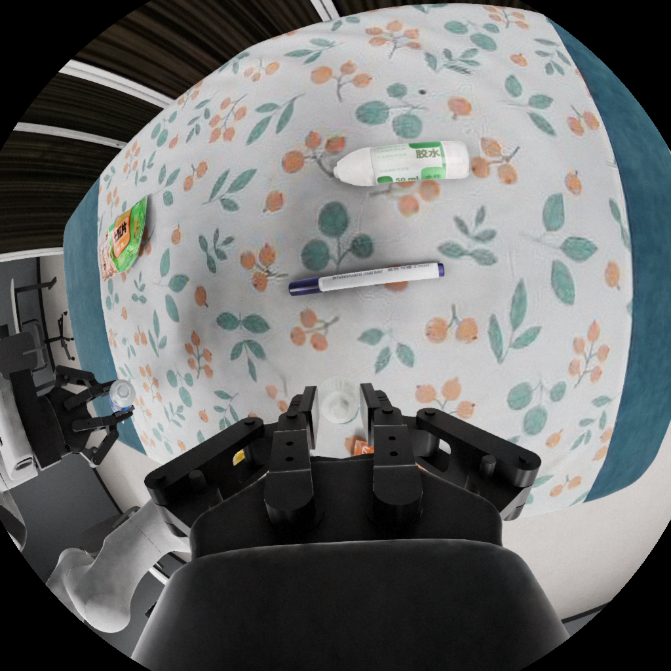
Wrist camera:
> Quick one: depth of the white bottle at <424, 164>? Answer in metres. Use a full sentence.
From the lens, the white bottle at <424, 164> is about 0.168 m away.
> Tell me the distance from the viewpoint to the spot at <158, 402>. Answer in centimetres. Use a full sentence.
The distance between the lens and the spot at <158, 402> is 40.1 cm.
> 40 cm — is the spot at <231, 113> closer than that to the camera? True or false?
true
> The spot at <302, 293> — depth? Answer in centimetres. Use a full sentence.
From where the picture was taken, the spot at <302, 293> is about 24.5 cm away.
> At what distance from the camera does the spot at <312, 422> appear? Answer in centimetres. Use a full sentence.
Seen from the camera, the spot at <312, 422> lies at a depth of 12.2 cm.
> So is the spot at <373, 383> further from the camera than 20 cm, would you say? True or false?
true
